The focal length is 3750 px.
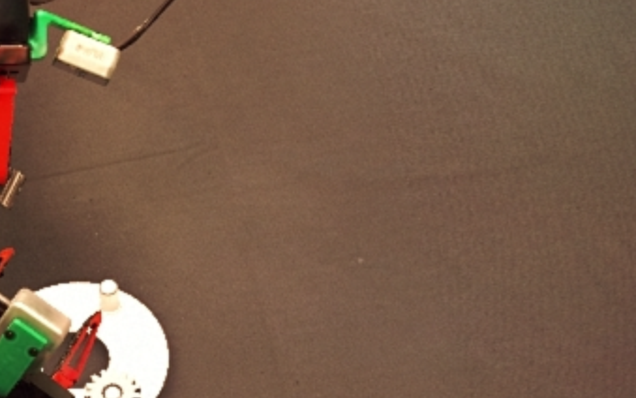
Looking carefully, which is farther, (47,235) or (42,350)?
(47,235)

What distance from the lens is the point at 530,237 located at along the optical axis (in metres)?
2.853

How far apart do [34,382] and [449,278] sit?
1.446 ft

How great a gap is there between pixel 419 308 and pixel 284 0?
30.8 centimetres

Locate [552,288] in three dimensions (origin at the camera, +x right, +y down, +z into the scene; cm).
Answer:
(17.7, 6.7, 282.7)

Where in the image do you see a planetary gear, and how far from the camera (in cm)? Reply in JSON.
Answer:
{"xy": [132, 395], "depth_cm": 273.5}

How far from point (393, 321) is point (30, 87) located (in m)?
0.356

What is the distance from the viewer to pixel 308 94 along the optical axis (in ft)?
9.612

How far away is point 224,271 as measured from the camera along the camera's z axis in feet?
9.309

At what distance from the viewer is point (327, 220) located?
2.863 metres

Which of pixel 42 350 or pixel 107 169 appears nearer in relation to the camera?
pixel 42 350

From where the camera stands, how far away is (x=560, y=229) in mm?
2857

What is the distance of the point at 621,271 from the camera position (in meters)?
2.836

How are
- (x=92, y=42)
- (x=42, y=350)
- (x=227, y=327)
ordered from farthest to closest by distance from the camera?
(x=227, y=327) → (x=92, y=42) → (x=42, y=350)

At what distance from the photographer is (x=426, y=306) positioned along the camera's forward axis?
2.819 meters

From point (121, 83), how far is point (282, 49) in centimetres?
13.0

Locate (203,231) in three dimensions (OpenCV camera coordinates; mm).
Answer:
(-87, 25, 2858)

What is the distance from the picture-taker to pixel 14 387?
2497 millimetres
